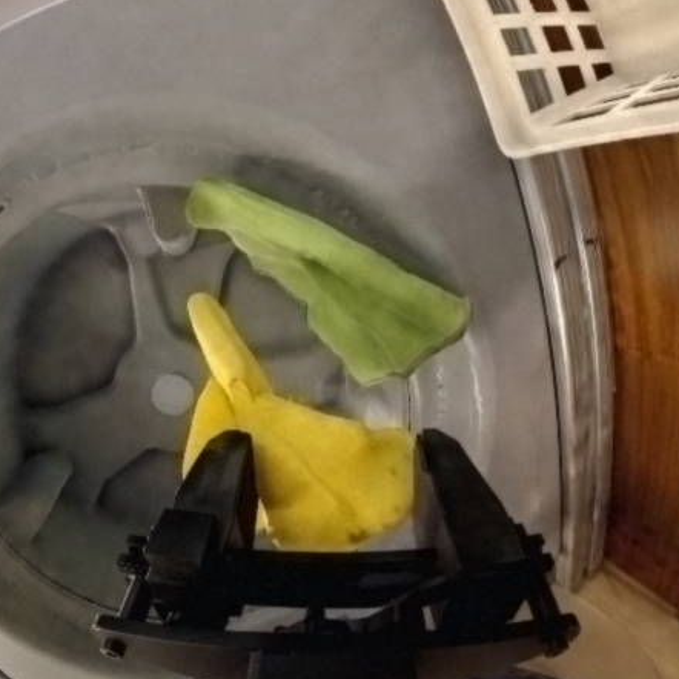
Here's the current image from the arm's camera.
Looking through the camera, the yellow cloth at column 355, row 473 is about 0.11 metres away.
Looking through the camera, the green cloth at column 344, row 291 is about 0.16 metres away.
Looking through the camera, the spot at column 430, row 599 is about 0.07 metres away.
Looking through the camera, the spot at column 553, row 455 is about 0.20 metres away.
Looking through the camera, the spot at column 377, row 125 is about 0.13 metres away.
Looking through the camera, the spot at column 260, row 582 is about 0.08 metres away.
